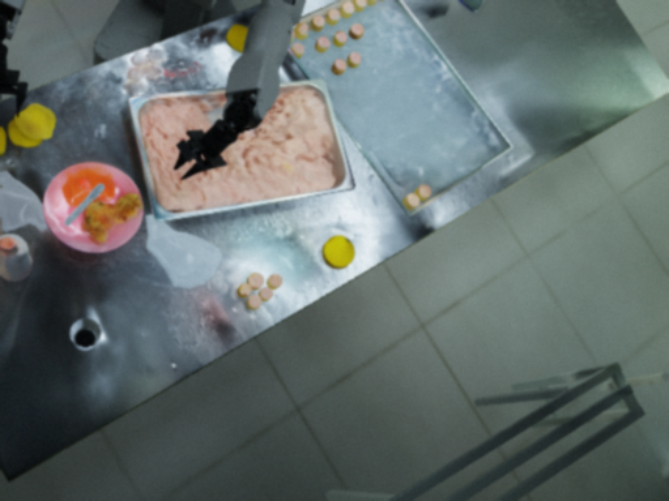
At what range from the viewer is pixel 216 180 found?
185.0 centimetres

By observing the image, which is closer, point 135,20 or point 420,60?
point 420,60

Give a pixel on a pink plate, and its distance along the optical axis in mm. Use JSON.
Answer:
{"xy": [77, 239], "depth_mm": 1715}

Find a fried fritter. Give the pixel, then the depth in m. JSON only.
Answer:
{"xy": [105, 214], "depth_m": 1.738}

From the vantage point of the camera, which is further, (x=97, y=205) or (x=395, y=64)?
(x=395, y=64)

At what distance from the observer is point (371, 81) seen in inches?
83.48

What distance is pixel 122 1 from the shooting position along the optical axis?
100.81 inches

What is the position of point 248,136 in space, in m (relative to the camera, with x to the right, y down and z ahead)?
(-0.224, -0.299, 1.928)

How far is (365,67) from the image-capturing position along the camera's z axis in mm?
2127

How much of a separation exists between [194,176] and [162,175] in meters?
0.078

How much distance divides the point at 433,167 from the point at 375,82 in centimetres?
29.6

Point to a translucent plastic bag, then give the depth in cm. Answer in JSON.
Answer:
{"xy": [13, 196], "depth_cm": 166.3}

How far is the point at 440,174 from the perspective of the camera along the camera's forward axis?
83.06 inches

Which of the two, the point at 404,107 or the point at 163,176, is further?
the point at 404,107

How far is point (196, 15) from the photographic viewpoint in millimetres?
2295

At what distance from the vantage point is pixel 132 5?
2.569 m

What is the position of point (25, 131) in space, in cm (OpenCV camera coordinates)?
(-73.5, -28.5, 175.3)

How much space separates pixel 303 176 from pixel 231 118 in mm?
354

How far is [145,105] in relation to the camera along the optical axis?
71.67 inches

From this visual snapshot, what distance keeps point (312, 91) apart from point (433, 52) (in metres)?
0.453
